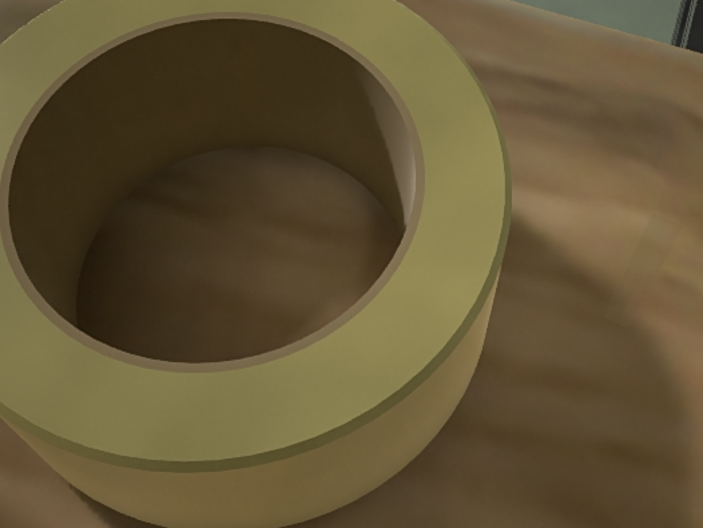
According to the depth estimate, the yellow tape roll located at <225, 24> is 21cm from the camera.
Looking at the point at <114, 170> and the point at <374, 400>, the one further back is the point at <114, 170>.
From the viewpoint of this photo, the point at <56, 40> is 21cm away.
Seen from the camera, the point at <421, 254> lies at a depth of 18cm.
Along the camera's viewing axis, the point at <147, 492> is 18cm out.
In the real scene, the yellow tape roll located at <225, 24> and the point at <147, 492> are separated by 10cm, point to point.
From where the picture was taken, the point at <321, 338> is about 18cm away.
